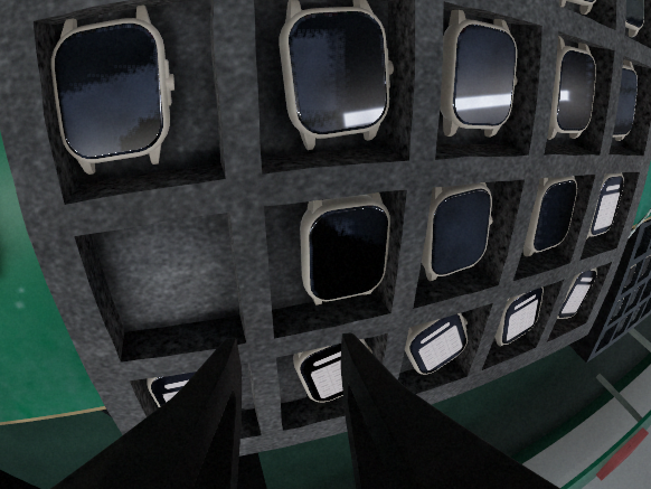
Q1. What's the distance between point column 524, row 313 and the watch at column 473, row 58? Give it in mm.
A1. 172 millimetres

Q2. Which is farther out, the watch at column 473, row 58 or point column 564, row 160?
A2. point column 564, row 160

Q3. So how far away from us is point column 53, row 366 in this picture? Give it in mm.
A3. 210 millimetres

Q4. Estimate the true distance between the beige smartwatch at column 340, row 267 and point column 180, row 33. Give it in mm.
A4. 112 millimetres

